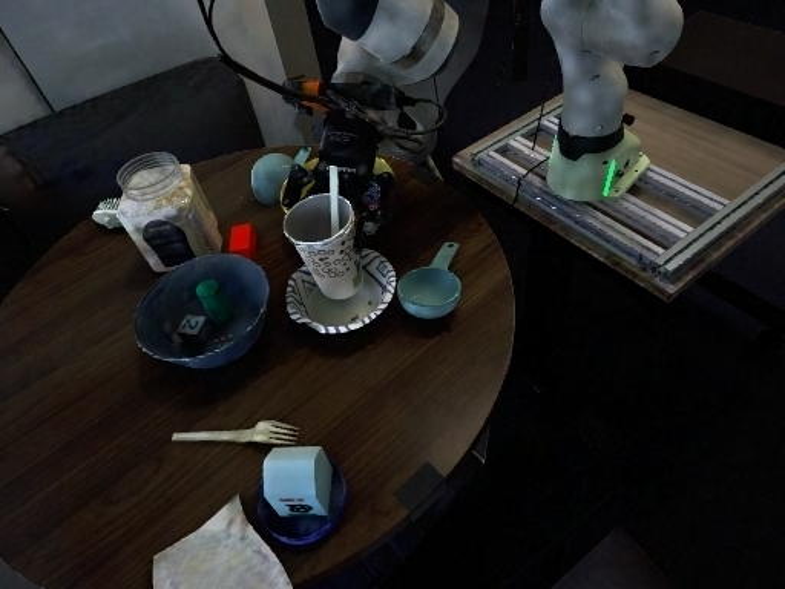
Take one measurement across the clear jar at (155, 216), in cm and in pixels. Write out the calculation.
Physical size ≈ 12.4 cm
Edges: (127, 230), (202, 193)
Apparent size = sqrt((202 - 127)^2 + (230 - 193)^2) = 84 px
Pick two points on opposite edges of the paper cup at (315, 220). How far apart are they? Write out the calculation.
Physical size ≈ 8.8 cm
Edges: (283, 231), (352, 208)
Apparent size = sqrt((352 - 283)^2 + (231 - 208)^2) = 73 px
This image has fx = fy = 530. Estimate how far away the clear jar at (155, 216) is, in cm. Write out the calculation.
Distance = focal length * physical size / apparent size = 530 * 12.4 / 84 = 78.2 cm
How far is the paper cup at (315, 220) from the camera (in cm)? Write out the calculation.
Distance = focal length * physical size / apparent size = 530 * 8.8 / 73 = 63.9 cm
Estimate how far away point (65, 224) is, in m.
1.908
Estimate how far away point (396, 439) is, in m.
0.590
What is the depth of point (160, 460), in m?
0.608
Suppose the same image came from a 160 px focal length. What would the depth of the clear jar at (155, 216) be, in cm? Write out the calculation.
Distance = focal length * physical size / apparent size = 160 * 12.4 / 84 = 23.6 cm
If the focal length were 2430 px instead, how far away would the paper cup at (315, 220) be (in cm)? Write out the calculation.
Distance = focal length * physical size / apparent size = 2430 * 8.8 / 73 = 292.9 cm
